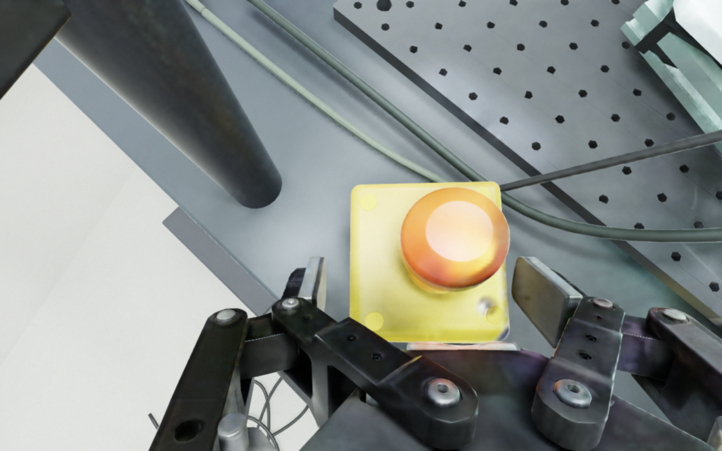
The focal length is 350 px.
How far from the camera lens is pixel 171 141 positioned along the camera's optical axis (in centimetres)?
13.3

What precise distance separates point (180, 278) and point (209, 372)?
0.98 m

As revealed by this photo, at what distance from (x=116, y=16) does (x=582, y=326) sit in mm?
137

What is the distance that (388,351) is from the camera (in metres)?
0.08

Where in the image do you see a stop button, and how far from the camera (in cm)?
(442, 242), 12.0 cm

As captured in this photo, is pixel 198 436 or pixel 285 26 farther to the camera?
pixel 285 26

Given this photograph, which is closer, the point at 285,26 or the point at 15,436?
the point at 285,26

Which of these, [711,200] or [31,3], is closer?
[31,3]

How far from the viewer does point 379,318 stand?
151 millimetres

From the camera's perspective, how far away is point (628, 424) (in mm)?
73

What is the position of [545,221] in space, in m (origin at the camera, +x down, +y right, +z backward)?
(-0.002, 0.101, -0.190)

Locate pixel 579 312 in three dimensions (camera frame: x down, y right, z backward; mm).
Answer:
(27, 68, -109)

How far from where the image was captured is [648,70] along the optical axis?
0.755 feet

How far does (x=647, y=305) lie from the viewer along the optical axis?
0.20 meters

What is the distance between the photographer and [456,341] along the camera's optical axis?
6.06 inches

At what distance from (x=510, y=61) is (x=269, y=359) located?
0.23 meters

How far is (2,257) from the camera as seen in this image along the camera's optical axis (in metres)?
0.95

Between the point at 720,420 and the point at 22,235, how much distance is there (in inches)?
53.48
